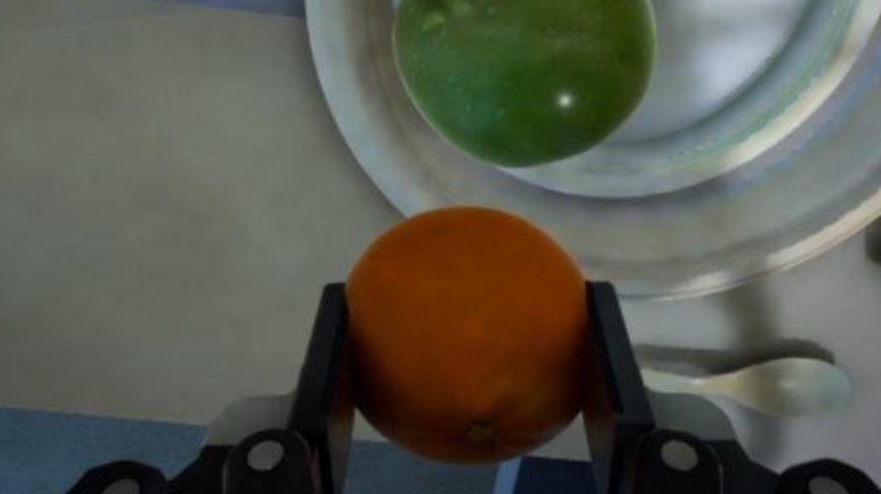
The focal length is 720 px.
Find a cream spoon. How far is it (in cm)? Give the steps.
Pixel: (822, 380)
Opposite edges: (661, 388), (850, 388)
Apparent span = 850 - 661 = 189 px
True span: about 8.3 cm
Distance from the camera = focal length * true span / apparent span = 720 * 8.3 / 189 = 31.6 cm
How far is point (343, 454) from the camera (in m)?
0.123
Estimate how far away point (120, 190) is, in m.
0.275
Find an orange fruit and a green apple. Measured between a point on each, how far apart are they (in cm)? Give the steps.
Orange fruit: pixel (444, 353), depth: about 11.9 cm
Green apple: pixel (520, 81), depth: about 17.1 cm
Offset across the image: about 5.3 cm
Depth offset = 17.1 - 11.9 = 5.2 cm
Total distance = sqrt(offset across the image^2 + depth offset^2) = sqrt(5.3^2 + 5.2^2) = 7.4 cm
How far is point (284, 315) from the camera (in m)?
0.303
